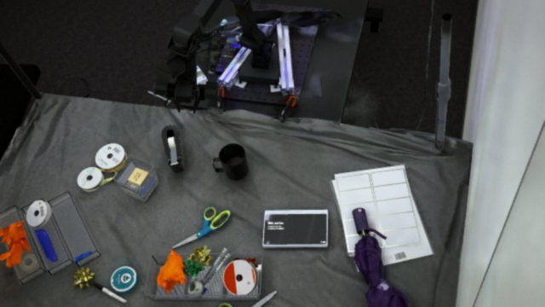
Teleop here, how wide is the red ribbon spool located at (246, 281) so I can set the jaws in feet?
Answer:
0.3
